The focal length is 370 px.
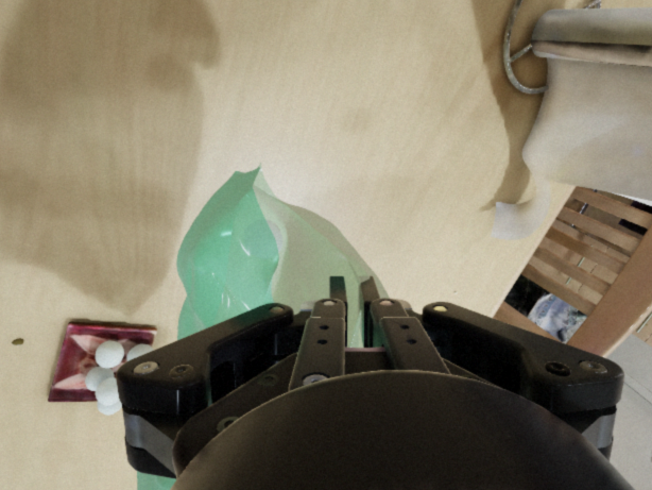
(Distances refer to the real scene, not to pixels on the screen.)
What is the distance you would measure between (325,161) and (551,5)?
0.275 metres

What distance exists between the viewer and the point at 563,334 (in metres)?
1.762

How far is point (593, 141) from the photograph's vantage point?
359mm

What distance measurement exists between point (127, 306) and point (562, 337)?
196.8cm

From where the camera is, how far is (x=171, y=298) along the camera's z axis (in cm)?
37.2

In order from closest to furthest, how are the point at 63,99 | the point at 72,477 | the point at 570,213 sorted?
the point at 63,99, the point at 72,477, the point at 570,213

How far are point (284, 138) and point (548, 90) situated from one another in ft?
1.015

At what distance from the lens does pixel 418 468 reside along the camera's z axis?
3.3 centimetres

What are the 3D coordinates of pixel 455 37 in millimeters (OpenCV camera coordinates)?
(121, -194, 345)

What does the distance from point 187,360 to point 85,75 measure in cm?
25.0

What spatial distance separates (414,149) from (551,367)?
0.332 m

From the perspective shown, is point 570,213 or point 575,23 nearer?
point 575,23

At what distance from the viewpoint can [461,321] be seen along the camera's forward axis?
12.0cm

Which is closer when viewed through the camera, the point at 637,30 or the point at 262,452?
the point at 262,452

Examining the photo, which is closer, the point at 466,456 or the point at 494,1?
the point at 466,456

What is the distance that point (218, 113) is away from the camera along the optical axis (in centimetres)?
30.1

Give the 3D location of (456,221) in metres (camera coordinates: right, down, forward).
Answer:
(0.168, -0.030, 0.476)

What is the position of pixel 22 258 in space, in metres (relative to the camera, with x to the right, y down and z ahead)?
(-0.242, 0.011, 0.301)

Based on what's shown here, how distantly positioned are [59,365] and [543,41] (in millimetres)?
556

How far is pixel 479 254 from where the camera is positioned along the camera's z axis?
1.742ft

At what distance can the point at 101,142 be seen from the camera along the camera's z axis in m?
0.280

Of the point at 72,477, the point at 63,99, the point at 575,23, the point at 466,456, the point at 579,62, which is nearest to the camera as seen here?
the point at 466,456

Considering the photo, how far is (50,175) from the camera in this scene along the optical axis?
0.279 m
